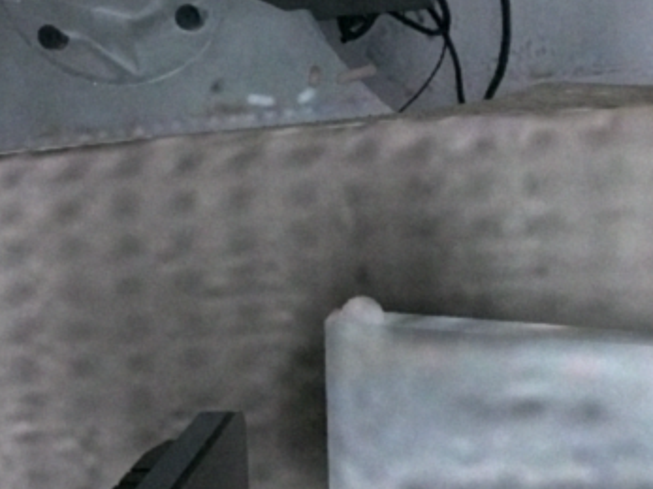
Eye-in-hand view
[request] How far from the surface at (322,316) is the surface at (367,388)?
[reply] roughly 17 millimetres
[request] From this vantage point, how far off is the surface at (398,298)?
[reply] roughly 150 millimetres
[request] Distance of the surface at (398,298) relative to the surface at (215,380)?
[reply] roughly 40 millimetres
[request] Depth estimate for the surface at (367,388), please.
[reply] roughly 145 millimetres
